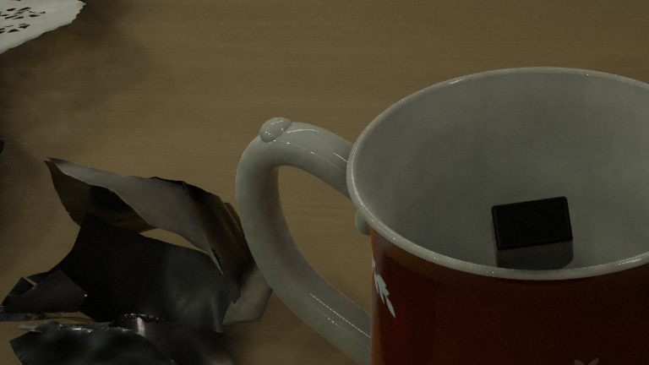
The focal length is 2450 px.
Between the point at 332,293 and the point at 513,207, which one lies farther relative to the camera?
the point at 332,293

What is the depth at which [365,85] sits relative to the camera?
2.605 feet

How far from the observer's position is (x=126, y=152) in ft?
2.516

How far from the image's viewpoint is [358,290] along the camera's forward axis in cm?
69.8

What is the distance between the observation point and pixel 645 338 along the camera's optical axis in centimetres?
56.4

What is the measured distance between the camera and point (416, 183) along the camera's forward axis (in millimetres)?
611

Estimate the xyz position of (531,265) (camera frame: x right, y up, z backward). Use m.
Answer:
(0.047, -0.019, -0.551)

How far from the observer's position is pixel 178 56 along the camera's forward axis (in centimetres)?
81.6

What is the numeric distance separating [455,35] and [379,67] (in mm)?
32

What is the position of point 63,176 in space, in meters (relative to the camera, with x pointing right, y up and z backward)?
(-0.070, 0.002, -0.660)

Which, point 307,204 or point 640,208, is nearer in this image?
point 640,208

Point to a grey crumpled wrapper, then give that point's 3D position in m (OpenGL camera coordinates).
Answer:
(135, 297), at (-0.052, -0.032, -0.680)

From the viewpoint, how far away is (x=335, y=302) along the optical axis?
633 millimetres

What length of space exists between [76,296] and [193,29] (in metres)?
0.210

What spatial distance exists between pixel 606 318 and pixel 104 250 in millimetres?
174

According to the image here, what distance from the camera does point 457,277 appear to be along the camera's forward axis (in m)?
0.550

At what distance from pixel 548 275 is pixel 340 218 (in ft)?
0.636

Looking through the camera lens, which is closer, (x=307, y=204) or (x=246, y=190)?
(x=246, y=190)
